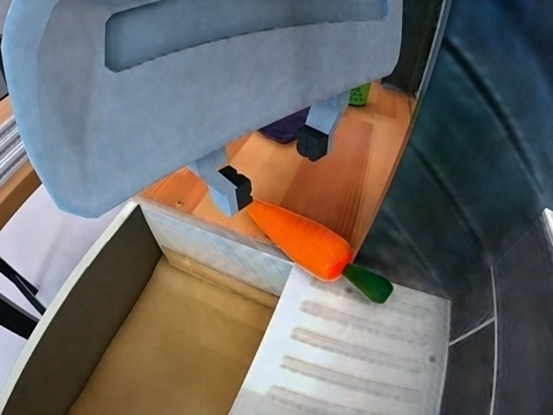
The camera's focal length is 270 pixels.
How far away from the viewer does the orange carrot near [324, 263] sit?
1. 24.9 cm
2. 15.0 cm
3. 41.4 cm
2
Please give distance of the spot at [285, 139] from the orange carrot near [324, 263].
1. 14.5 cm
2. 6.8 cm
1
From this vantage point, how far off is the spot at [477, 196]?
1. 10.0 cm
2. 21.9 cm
1
